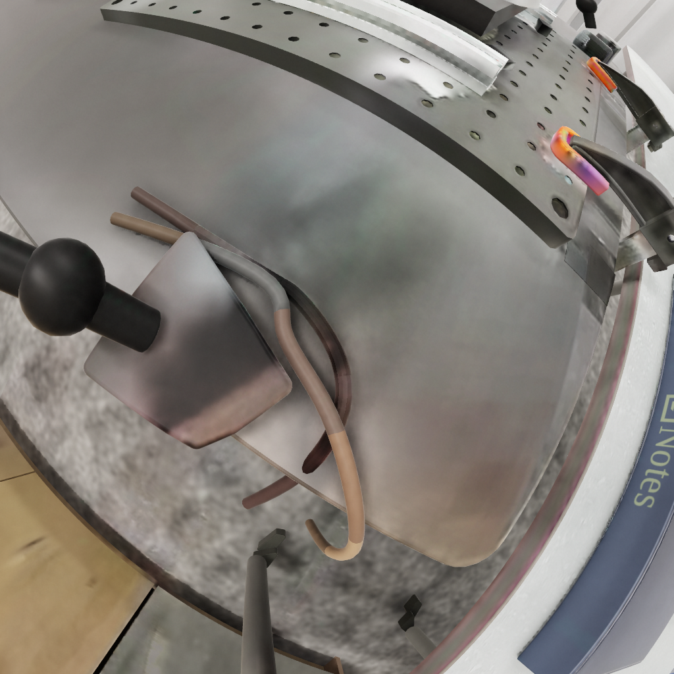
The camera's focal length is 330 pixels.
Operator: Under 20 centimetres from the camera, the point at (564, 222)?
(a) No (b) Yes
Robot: (b) Yes
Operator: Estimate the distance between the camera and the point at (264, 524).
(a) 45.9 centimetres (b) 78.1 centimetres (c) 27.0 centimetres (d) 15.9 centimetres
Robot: (b) 78.1 centimetres
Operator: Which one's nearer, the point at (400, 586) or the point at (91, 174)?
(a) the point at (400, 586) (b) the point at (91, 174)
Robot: (b) the point at (91, 174)
